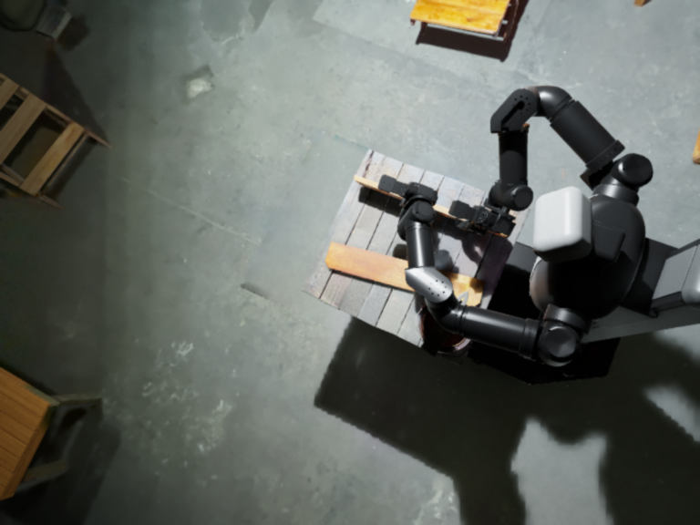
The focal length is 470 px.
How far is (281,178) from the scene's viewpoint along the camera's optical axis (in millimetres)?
2772

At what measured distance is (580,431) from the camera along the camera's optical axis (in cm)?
221.2

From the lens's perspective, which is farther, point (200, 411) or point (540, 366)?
point (200, 411)

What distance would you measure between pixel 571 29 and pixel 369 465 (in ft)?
8.611

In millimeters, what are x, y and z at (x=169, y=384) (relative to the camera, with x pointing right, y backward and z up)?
(-1010, -2615, -679)

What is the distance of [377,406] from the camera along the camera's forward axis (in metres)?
2.395

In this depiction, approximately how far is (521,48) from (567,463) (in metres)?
2.221

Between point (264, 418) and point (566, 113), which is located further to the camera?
point (264, 418)

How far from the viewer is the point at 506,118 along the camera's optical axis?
47.64 inches

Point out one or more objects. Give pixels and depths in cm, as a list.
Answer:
- wooden plank (360,263): 170.9 cm

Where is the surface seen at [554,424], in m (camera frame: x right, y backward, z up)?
(0.977, -2.237, -0.772)

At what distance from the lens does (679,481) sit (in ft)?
6.890

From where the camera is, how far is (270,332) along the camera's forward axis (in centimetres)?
257.9

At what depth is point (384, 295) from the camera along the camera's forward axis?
66.65 inches

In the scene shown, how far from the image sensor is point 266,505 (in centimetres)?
238.4

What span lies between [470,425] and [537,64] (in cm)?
200.6

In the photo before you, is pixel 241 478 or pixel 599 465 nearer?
pixel 599 465

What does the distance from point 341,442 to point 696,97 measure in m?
2.579
